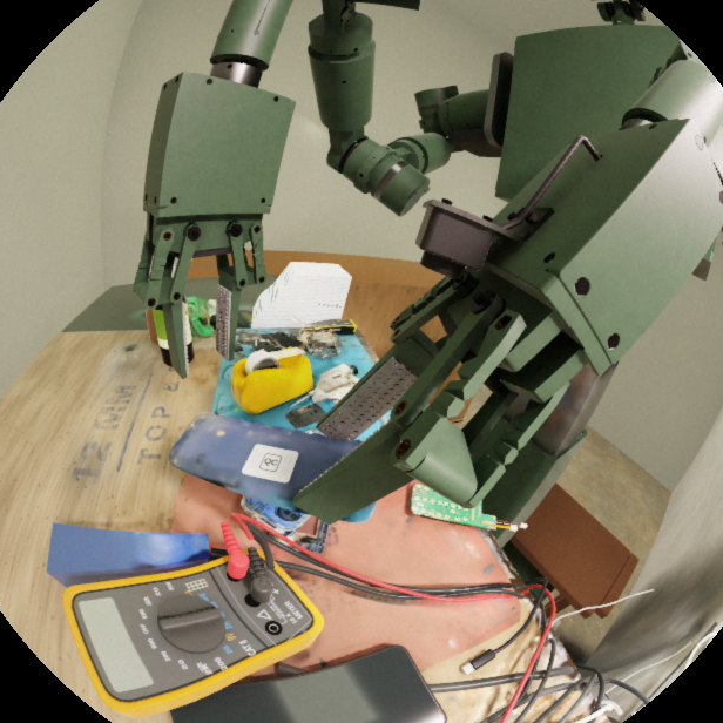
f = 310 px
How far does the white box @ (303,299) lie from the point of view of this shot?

22.8 inches

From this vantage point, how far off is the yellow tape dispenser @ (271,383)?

14.2 inches

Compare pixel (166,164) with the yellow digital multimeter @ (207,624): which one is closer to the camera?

the yellow digital multimeter @ (207,624)

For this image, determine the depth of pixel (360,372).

19.0 inches

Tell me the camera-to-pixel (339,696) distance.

4.2 inches

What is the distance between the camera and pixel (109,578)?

4.5 inches

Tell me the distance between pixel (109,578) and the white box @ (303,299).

21.0 inches

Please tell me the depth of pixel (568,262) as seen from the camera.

2.5 inches

